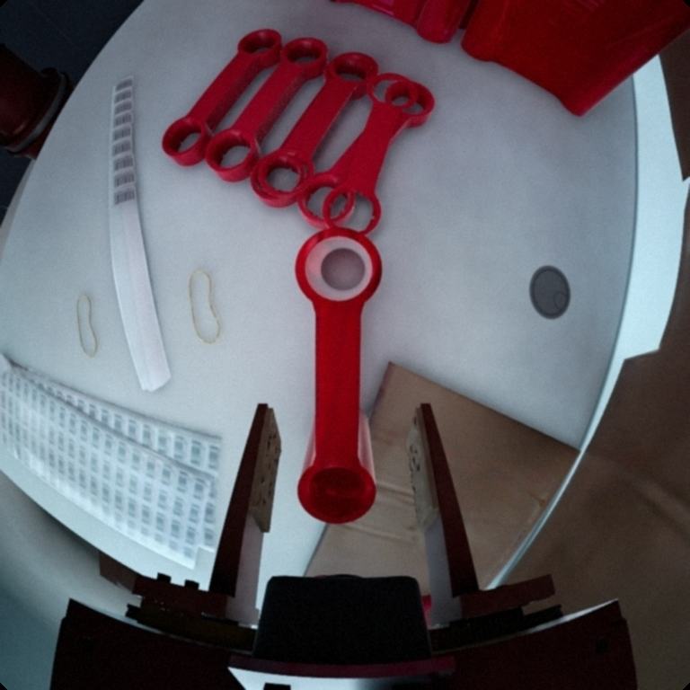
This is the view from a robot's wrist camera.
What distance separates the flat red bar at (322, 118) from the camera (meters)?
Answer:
That's 0.204 m.
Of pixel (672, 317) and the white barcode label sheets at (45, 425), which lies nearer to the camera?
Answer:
Pixel (672, 317) is in front.
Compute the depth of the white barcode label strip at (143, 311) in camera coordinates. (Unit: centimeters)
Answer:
About 22.9 cm from the camera.
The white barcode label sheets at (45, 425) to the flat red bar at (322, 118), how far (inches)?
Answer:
It comes to 15.1 in.
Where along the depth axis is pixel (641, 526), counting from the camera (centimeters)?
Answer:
It's roughly 12.2 cm from the lens.
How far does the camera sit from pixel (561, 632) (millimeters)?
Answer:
Looks like 44 mm.
